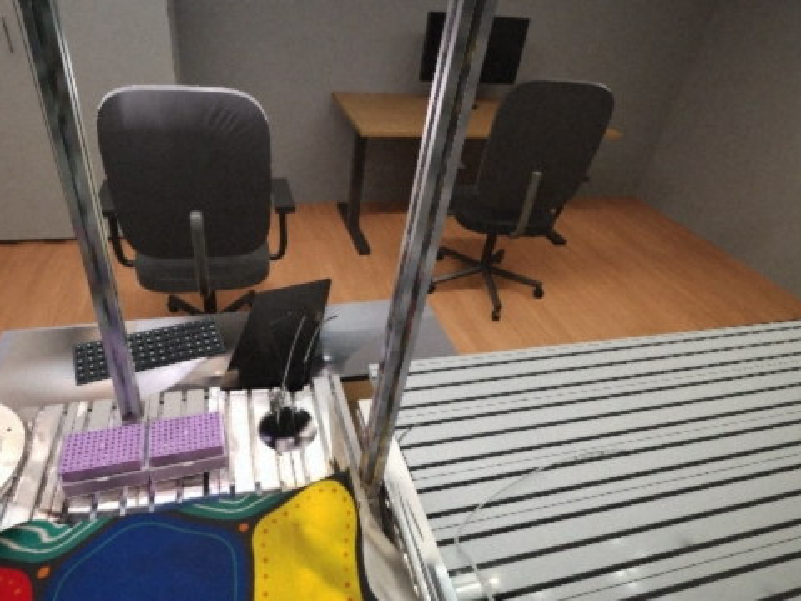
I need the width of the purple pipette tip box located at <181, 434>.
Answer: 4.7 inches
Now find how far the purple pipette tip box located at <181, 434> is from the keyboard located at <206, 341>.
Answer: 11.9 inches
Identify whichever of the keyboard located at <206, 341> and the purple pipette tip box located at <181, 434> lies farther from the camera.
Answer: the keyboard
